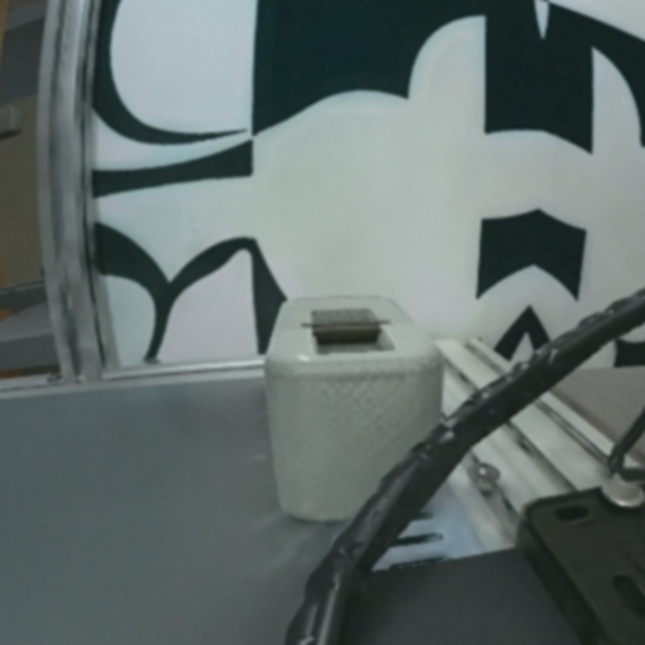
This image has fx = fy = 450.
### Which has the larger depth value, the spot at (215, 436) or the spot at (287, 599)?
spot at (215, 436)

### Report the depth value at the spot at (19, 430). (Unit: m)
0.204

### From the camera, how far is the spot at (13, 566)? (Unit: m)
0.107

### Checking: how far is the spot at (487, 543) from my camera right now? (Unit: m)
0.117

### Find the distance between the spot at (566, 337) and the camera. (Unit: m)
0.116

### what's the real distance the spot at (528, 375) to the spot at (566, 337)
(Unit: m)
0.019

